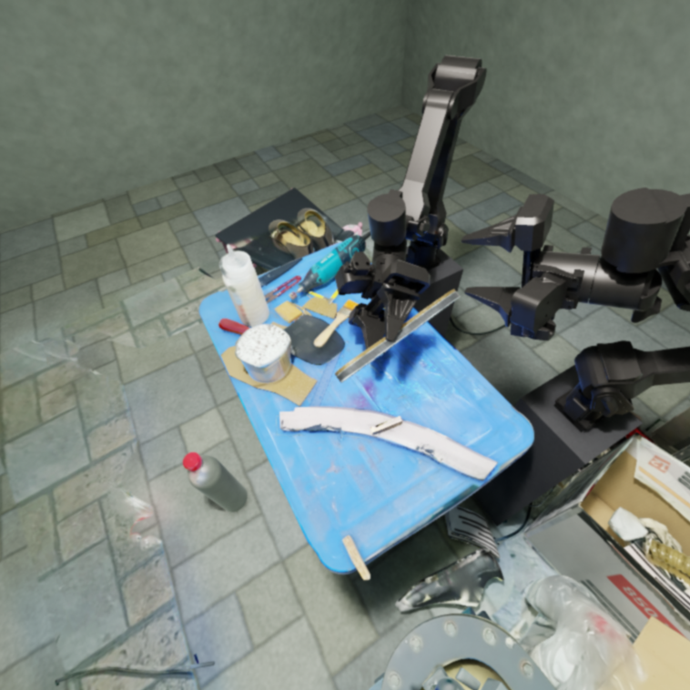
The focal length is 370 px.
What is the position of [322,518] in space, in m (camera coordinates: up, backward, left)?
(-0.264, -0.560, 0.034)

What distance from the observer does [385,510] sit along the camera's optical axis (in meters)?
0.56

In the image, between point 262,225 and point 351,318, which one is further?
point 262,225

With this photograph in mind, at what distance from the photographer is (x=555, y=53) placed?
5.382 feet

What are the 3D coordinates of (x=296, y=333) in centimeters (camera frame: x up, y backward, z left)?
(2.4, -76.9, 10.3)

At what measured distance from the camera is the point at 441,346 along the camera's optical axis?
74.2 centimetres

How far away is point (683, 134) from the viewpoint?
4.561 ft

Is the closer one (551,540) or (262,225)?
(551,540)

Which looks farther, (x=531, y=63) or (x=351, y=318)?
(x=531, y=63)

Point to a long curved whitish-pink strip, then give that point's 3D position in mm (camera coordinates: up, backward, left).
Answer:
(445, 449), at (-170, -599, -163)

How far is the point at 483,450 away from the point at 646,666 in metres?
0.44

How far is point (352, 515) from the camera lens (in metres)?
0.56

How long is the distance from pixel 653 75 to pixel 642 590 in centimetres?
175.0

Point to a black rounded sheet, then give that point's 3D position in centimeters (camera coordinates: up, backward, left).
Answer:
(336, 343), at (0.3, -75.2, 1.8)

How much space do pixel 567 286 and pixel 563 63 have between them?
1.84 metres

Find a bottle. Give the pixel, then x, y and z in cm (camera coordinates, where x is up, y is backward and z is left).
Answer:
(212,485), at (-32.7, -85.5, 30.9)

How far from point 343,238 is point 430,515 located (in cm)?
95.6

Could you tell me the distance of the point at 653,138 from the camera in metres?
1.48

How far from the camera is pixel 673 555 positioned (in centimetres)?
78.6

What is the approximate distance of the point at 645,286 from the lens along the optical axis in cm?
39.2
